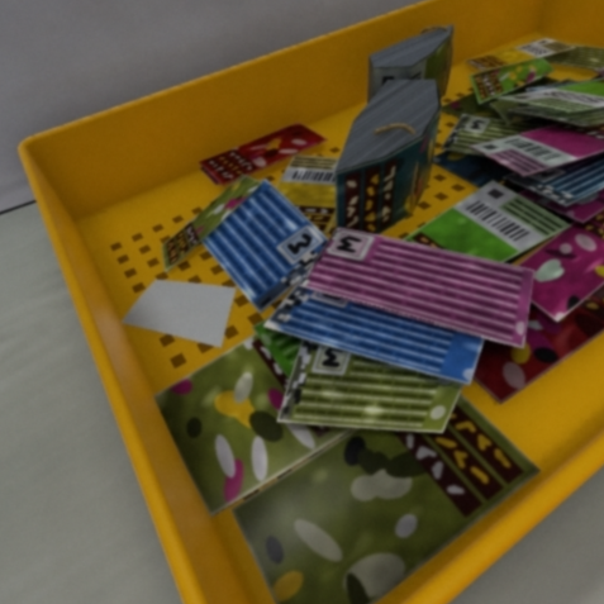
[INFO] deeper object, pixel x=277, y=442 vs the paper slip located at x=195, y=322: paper slip located at x=195, y=322
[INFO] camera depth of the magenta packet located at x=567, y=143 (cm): 13.3
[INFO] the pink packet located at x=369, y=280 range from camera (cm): 10.3
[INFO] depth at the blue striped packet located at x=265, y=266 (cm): 11.8
